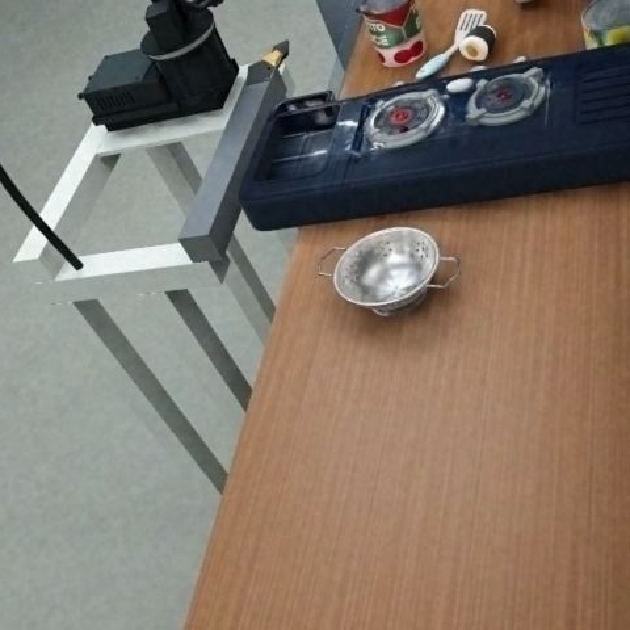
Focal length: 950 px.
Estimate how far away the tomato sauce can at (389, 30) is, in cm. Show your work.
Real size ≈ 5.9 cm
Endpoints: (372, 39), (418, 15)
Apparent size = √((418 - 372)² + (39 - 15)²) = 52 px
Distance = focal length · real size / apparent size = 950 · 5.9 / 52 = 107.8 cm
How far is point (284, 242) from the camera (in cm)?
154.0
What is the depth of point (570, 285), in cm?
79.5
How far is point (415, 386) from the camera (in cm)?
78.7
